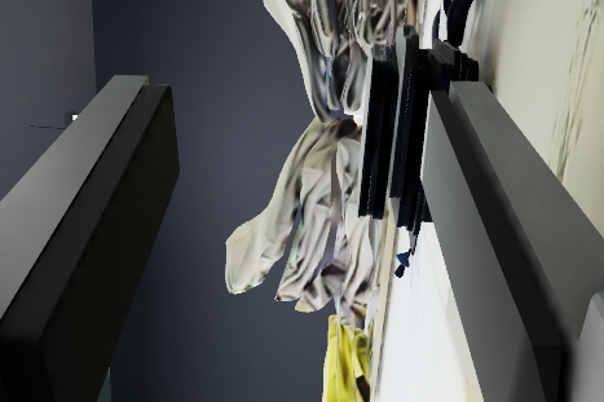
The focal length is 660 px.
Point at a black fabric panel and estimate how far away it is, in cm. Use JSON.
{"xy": [361, 188], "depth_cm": 45.1}
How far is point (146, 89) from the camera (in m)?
0.078
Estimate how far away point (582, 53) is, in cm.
27.5
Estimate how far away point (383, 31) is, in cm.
91.0
